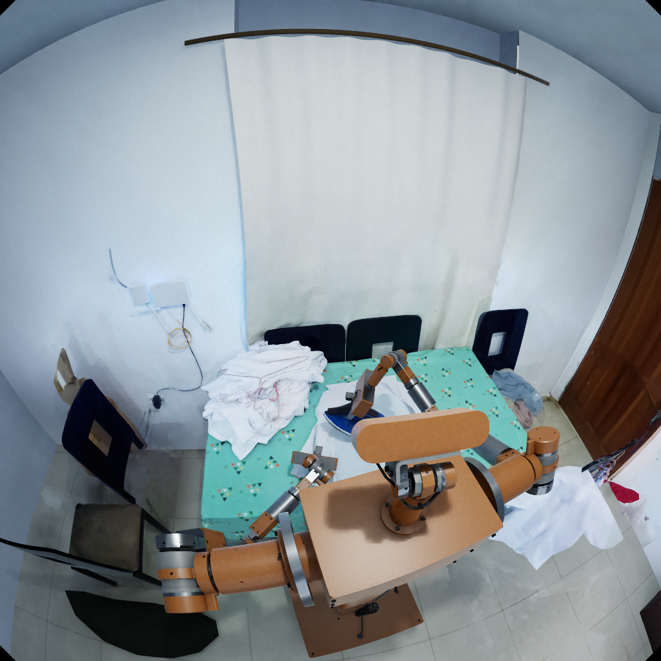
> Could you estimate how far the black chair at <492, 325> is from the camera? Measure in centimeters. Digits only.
172.0
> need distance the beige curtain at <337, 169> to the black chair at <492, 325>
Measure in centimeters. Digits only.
126.9
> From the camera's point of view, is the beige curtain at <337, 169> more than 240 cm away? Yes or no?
no
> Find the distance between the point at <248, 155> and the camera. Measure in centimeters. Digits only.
101.6
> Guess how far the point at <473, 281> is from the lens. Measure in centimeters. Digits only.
150.4
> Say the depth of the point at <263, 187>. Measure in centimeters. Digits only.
112.0
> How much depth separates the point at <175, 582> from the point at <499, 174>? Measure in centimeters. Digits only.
85.6
